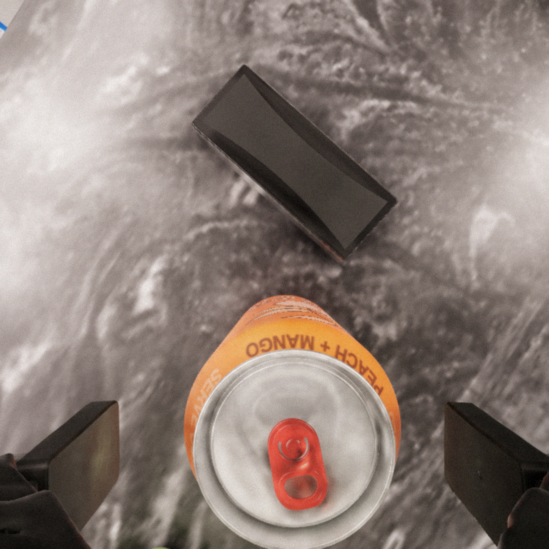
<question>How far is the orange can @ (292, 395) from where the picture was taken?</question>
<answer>Maybe 11.8 centimeters.</answer>
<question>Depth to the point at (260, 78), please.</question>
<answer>About 24.0 centimeters.</answer>
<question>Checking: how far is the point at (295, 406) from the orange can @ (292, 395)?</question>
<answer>I'd say 0.3 centimeters.</answer>
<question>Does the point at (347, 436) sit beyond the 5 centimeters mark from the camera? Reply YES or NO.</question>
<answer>YES</answer>
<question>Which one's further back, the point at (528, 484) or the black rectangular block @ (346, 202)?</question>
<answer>The black rectangular block @ (346, 202) is further away.</answer>
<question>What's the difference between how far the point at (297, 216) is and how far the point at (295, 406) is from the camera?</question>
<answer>Around 12.2 centimeters deeper.</answer>
